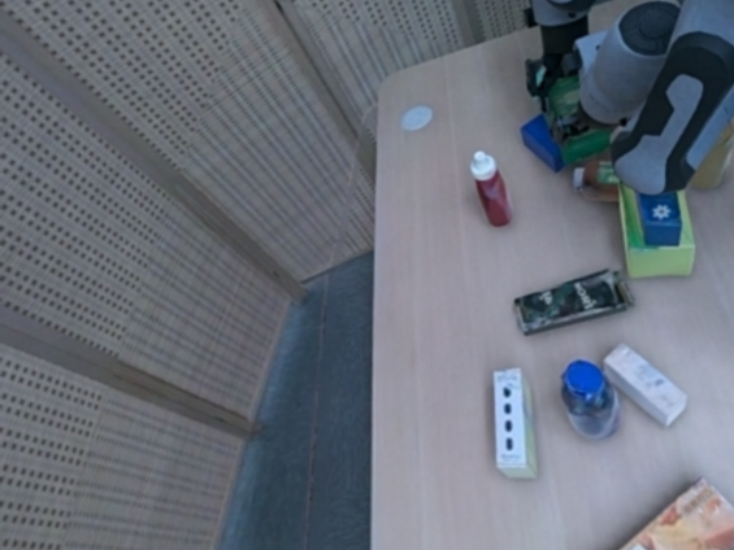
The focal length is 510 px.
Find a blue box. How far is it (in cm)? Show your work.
Location: (542, 139)
Opposite edges: (529, 122), (555, 172)
Apparent span = √((555 - 529)² + (172 - 122)²) = 56 px
Real span ≈ 11.0 cm
Distance from the camera = focal length · real span / apparent span = 510 · 11.0 / 56 = 100.2 cm
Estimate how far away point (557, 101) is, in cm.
91.0
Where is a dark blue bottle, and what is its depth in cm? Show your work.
Location: (591, 418)
Opposite edges: (566, 412), (616, 392)
Apparent span = √((616 - 566)² + (412 - 392)²) = 54 px
Real span ≈ 6.5 cm
Distance from the camera = focal length · real span / apparent span = 510 · 6.5 / 54 = 61.4 cm
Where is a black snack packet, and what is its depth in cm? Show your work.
Location: (568, 296)
Opposite edges: (518, 319), (628, 286)
Apparent span = √((628 - 518)² + (319 - 286)²) = 115 px
Real span ≈ 17.6 cm
Distance from the camera = focal length · real span / apparent span = 510 · 17.6 / 115 = 78.1 cm
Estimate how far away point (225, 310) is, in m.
1.597
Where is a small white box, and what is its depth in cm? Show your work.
Location: (639, 385)
Opposite edges: (632, 398), (656, 369)
Apparent span = √((656 - 632)² + (398 - 369)²) = 38 px
Real span ≈ 5.1 cm
Distance from the camera = focal length · real span / apparent span = 510 · 5.1 / 38 = 68.4 cm
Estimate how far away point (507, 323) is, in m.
0.829
